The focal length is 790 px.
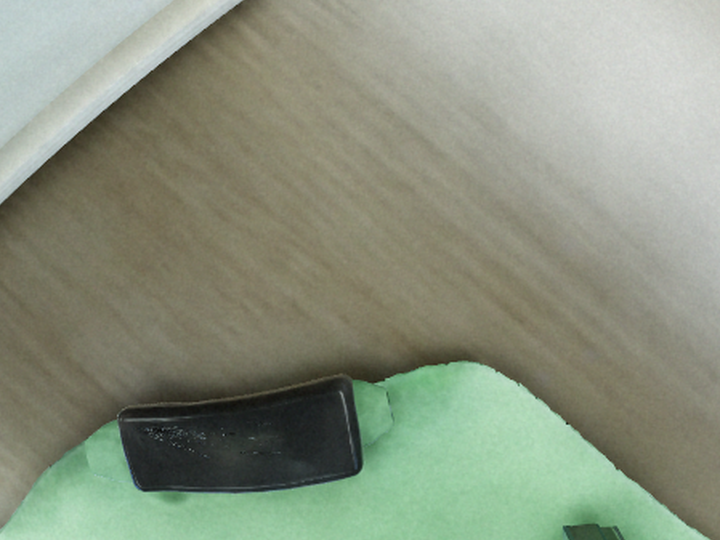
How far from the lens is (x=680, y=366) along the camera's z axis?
155 millimetres

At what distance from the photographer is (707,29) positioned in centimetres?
15.0

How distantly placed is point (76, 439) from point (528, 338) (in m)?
0.102

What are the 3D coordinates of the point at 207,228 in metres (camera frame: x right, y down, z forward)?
(-0.032, -0.009, 0.162)

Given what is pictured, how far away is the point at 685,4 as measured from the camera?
150 millimetres

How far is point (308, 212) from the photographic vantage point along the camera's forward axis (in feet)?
0.526

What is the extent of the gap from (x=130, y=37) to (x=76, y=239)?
4.5cm

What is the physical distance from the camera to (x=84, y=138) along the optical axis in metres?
0.164

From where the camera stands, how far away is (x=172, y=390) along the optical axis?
0.544 ft

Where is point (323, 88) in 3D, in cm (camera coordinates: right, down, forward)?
(-0.8, -3.7, 15.8)

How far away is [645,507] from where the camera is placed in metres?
0.156

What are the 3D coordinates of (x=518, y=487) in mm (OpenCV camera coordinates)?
(33, 45, 158)

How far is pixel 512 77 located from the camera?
0.154m

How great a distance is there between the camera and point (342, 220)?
0.160 metres
